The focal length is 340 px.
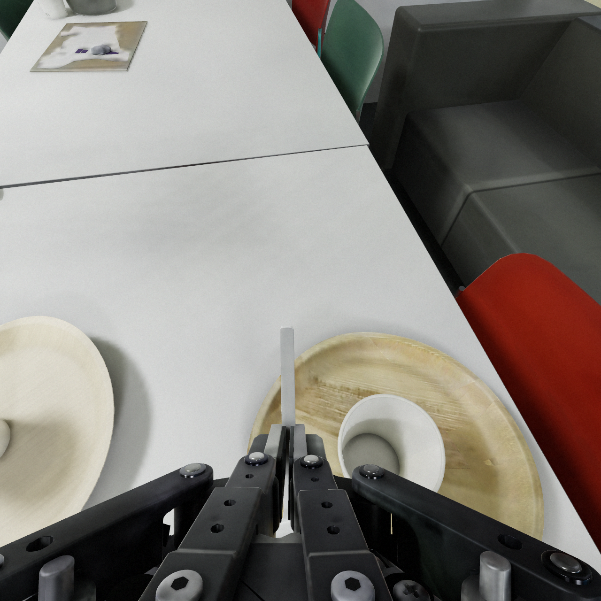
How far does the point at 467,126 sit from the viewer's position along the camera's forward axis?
131.8 centimetres

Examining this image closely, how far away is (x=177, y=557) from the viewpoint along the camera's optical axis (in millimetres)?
57

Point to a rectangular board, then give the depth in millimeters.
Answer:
(97,46), 797 millimeters

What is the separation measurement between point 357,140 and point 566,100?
1.186 m

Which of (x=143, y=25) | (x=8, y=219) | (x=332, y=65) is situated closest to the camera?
(x=8, y=219)

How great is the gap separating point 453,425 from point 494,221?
0.893 metres

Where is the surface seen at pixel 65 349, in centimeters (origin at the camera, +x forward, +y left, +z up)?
(36.3, 25.4, -5.3)

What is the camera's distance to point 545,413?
49.5cm

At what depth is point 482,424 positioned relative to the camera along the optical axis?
33.2 centimetres

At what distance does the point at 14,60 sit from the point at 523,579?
46.29 inches

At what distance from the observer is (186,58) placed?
803mm

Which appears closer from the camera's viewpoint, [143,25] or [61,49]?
[61,49]

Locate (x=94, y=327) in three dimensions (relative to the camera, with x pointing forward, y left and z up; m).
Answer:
(0.399, 0.244, -0.032)

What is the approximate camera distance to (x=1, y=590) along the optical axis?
0.201 feet

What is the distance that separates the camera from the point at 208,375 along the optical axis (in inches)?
14.49

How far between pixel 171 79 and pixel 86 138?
259mm

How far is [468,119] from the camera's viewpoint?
1.347 metres

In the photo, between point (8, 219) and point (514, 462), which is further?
point (8, 219)
